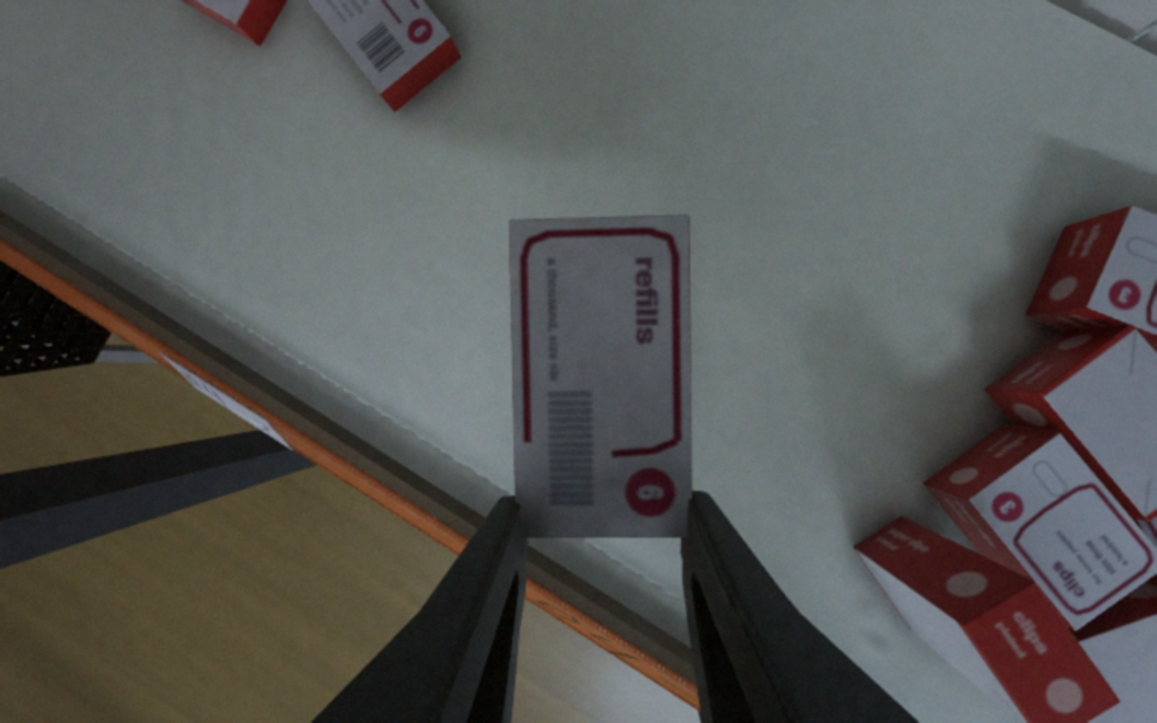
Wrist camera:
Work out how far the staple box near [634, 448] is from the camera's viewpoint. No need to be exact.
9cm

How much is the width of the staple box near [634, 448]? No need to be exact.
4cm

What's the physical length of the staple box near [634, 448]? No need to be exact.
7cm

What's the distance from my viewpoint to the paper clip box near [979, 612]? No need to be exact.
12cm

